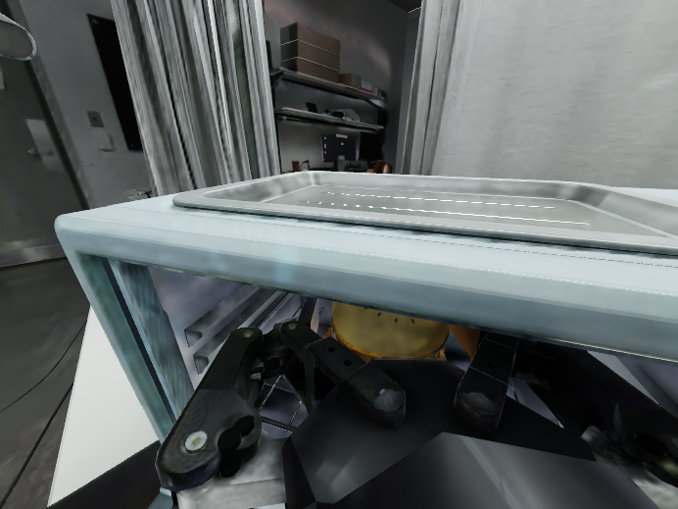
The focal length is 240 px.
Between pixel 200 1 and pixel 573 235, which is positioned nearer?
pixel 573 235

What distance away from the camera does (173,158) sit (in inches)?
59.36

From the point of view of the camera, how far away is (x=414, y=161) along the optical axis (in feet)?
3.827

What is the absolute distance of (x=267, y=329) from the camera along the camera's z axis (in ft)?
0.741

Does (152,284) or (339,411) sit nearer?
(339,411)

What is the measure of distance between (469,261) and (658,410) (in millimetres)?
79

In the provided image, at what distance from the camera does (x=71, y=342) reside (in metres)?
1.394

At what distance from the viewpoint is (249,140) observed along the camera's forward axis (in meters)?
1.691

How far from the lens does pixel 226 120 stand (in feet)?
5.084

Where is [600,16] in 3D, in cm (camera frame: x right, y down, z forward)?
(72.9, -66.2, 63.6)

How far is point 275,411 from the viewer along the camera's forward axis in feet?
0.634

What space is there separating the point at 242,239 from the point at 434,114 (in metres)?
1.248

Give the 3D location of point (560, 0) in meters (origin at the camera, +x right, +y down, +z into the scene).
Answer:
(0.663, -0.754, 0.686)

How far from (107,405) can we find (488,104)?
1249 mm

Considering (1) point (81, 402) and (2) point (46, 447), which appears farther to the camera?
(2) point (46, 447)

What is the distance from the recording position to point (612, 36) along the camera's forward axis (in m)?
0.628

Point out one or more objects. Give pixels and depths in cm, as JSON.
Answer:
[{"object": "metal tray", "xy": [550, 214], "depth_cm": 12.4}]

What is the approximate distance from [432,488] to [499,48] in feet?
4.036
